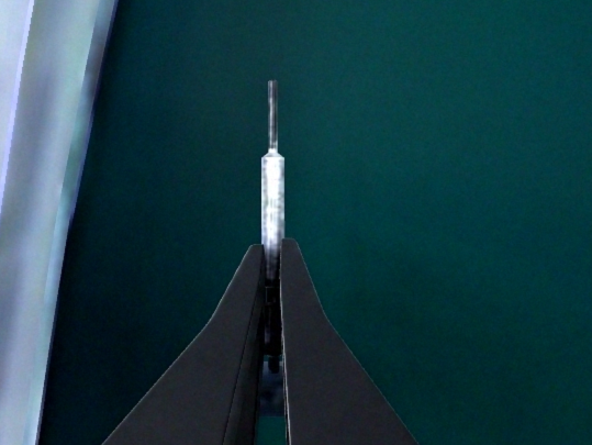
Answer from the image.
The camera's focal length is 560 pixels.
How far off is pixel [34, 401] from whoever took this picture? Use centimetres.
21.3
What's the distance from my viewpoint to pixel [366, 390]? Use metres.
0.082
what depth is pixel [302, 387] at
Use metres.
0.083
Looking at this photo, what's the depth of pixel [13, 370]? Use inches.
8.0
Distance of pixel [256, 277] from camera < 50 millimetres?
Nope
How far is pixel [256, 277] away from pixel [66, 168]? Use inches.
4.2
